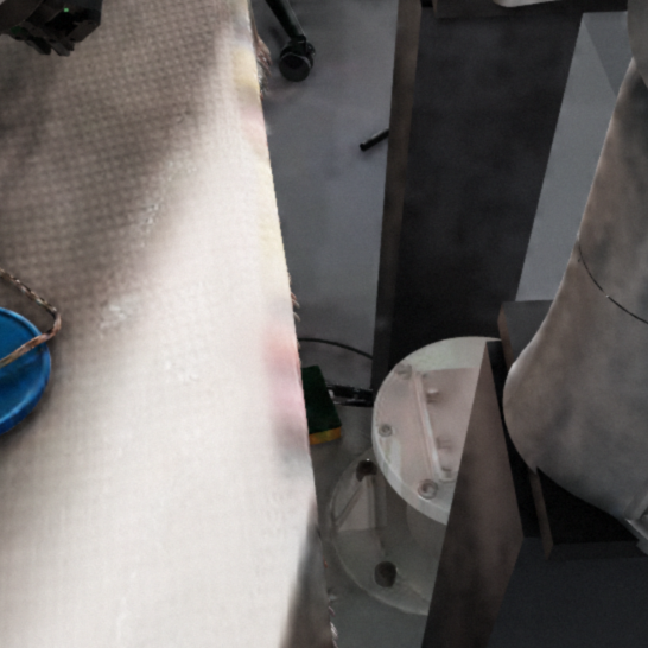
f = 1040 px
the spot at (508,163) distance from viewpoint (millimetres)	1041
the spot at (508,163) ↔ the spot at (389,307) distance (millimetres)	267
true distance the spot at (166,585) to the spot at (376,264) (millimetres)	1202
